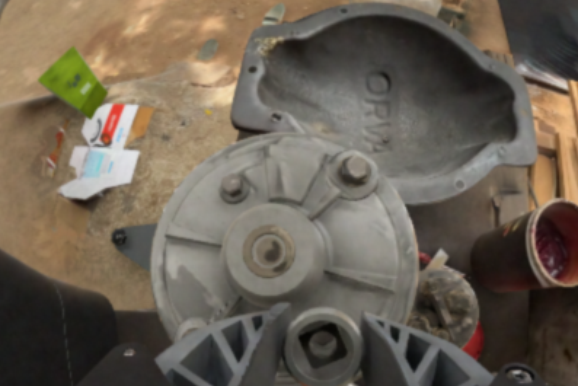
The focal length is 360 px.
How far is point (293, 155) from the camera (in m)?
0.170
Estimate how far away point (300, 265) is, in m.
0.142
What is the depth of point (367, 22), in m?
0.463
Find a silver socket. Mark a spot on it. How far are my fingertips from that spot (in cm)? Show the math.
Where the fingertips would meet: pixel (323, 336), depth ≈ 12.0 cm
Silver socket: pixel (305, 369), depth ≈ 9.8 cm
Ahead = object depth − fingertip depth = 9.8 − 12.0 = -2.2 cm
Right of the fingertips ≈ -0.4 cm
Down from the fingertips ≈ 0.3 cm
Total distance = √(ahead² + right² + down²) = √((-2.2)² + (-0.4)² + 0.3²) = 2.3 cm
